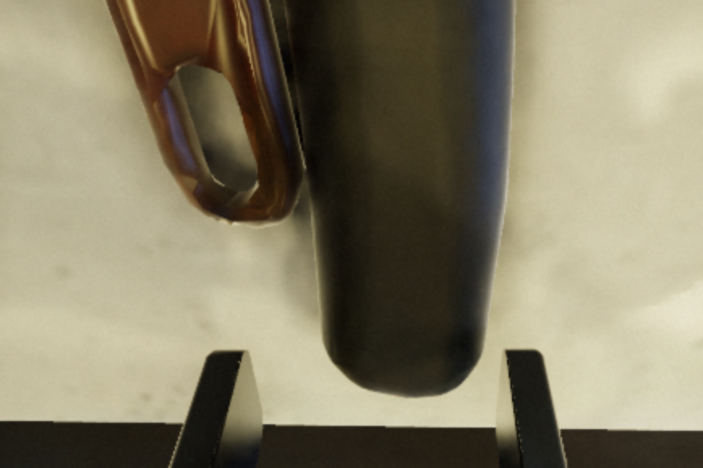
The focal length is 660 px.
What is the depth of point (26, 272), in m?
0.121
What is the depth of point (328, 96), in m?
0.082
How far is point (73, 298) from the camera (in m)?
0.125
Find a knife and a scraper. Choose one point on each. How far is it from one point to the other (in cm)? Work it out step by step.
Knife: at (430, 49), depth ≈ 7.7 cm
Scraper: at (185, 8), depth ≈ 8.3 cm
Difference across the image ≈ 3.2 cm
Depth difference = 8.3 − 7.7 = 0.6 cm
Distance = √(difference across the image² + depth difference²) = √(3.2² + 0.6²) = 3.3 cm
